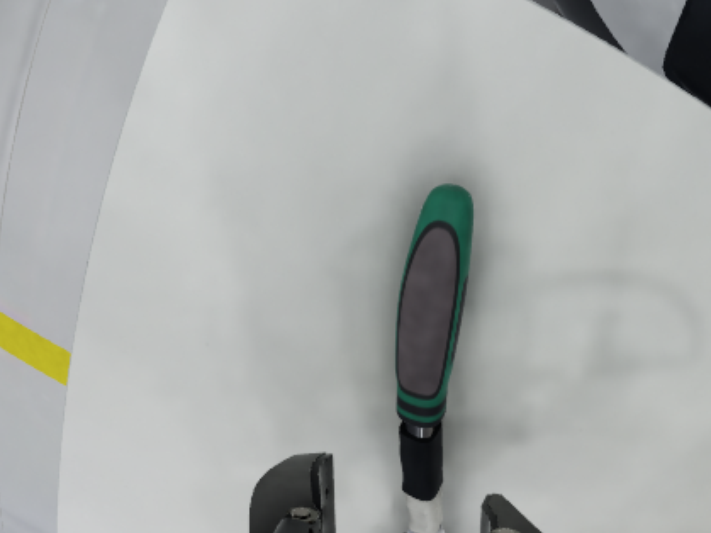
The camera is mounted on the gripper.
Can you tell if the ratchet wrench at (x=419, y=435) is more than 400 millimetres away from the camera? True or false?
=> false
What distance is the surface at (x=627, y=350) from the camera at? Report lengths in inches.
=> about 7.7 inches
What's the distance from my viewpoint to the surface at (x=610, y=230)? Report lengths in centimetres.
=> about 17.6 centimetres
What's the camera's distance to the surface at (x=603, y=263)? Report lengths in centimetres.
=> about 18.1 centimetres
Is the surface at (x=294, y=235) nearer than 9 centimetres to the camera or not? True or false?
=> false
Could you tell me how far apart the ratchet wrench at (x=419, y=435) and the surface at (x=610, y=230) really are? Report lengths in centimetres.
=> about 10.1 centimetres
